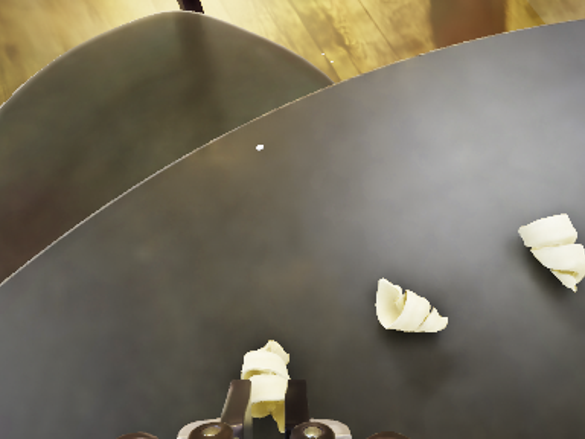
How far does the point at <378, 177> sit from the point at <73, 233>? (in centimeters)
I'd say 14.8 centimeters.
Range to the point at <35, 17>? (in centimeters)
Looks like 117.7 centimeters.
Which of the point at <156, 203> and the point at <351, 72> is at the greater distance from the camera?
I'd go with the point at <351, 72>.
what depth is the point at <567, 424> at
(in centimeters)
Close to 19.9 centimeters.
Are the camera and the point at <73, 233> separated by more than 10 centimeters? (Y/N)
Y
What's the z-distance of the point at <227, 352> from the camera? (in centimeters)
About 20.9 centimeters.
What's the distance from my viewpoint to the point at <378, 177>? (in centimeters)
About 23.1 centimeters from the camera.
